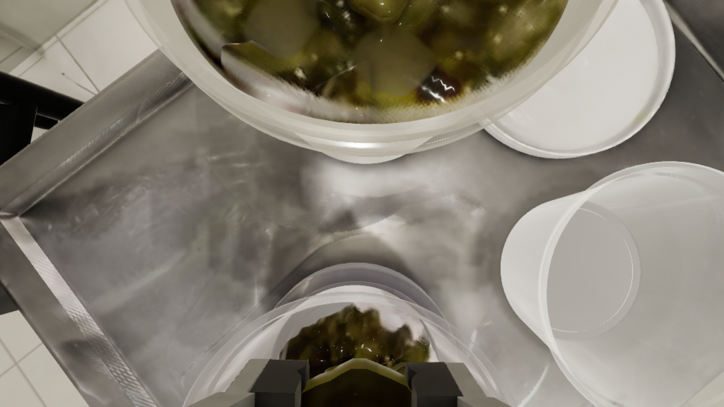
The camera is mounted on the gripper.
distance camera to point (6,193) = 26.2 cm
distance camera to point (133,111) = 26.6 cm
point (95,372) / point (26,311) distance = 7.8 cm
